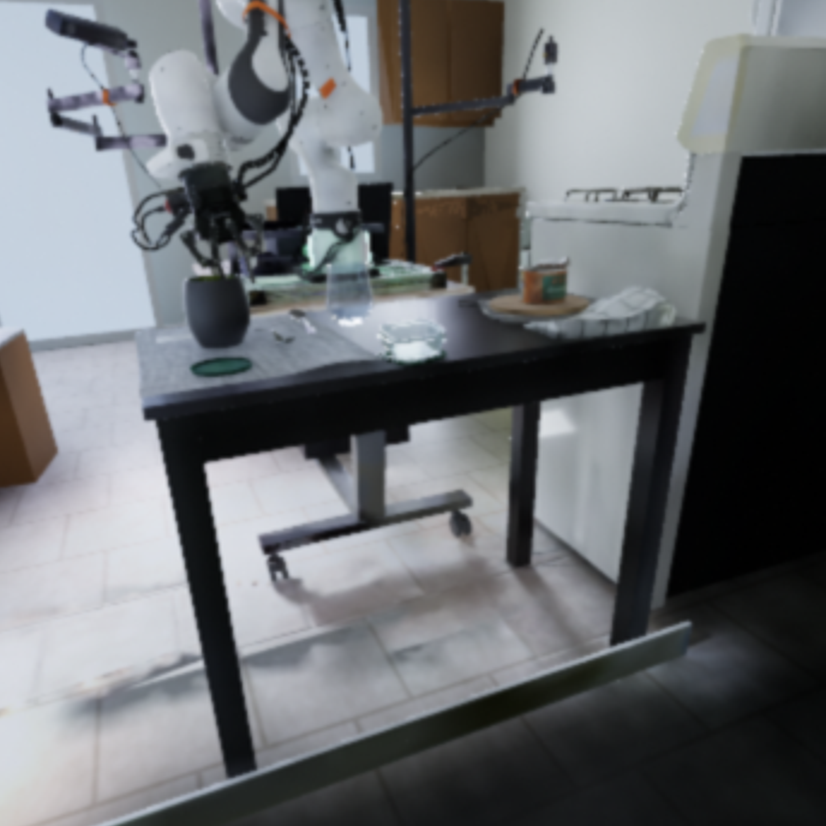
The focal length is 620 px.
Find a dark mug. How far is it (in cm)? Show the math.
Position in the image: (226, 298)
Edge pixels: (185, 310), (249, 310)
Size in the image = 249 - 185 = 64 px
Actual size ≈ 9.9 cm
Distance from the camera = focal length * actual size / size in the image = 620 * 9.9 / 64 = 95.9 cm
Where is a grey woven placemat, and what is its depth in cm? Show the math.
Position in the image: (270, 358)
Edge pixels: (139, 364), (340, 334)
Size in the image = sqrt((340 - 139)^2 + (364 - 334)^2) = 203 px
Actual size ≈ 33.2 cm
Distance from the camera = focal length * actual size / size in the image = 620 * 33.2 / 203 = 101.4 cm
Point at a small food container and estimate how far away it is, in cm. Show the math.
Position in the image: (406, 332)
Edge pixels: (382, 338), (446, 338)
Size in the image = 446 - 382 = 64 px
Actual size ≈ 9.2 cm
Distance from the camera = focal length * actual size / size in the image = 620 * 9.2 / 64 = 89.1 cm
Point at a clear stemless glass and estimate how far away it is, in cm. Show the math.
Position in the image: (354, 289)
Edge pixels: (349, 261), (349, 323)
Size in the image = 323 - 261 = 62 px
Actual size ≈ 10.7 cm
Distance from the camera = focal length * actual size / size in the image = 620 * 10.7 / 62 = 107.0 cm
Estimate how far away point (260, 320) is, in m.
1.214
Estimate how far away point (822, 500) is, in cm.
158.9
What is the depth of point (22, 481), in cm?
233.6
